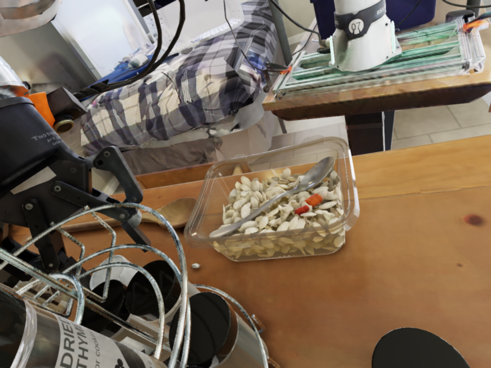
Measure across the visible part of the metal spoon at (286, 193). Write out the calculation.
Actual size ≈ 15.5 cm
Edges: (223, 235), (334, 162)
Apparent size = √((334 - 223)² + (235 - 162)²) = 133 px
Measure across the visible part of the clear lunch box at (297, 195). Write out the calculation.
Actual size ≈ 18.1 cm
Edges: (194, 204), (357, 191)
Apparent size = √((357 - 194)² + (204 - 191)²) = 164 px
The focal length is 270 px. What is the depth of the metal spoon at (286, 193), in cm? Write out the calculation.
Depth = focal length × actual size / apparent size = 270 × 15.5 / 133 = 31.5 cm
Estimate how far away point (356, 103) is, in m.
0.783
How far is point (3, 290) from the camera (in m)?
0.074
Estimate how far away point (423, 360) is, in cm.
13.8
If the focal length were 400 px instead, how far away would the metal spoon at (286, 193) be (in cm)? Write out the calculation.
Depth = focal length × actual size / apparent size = 400 × 15.5 / 133 = 46.6 cm
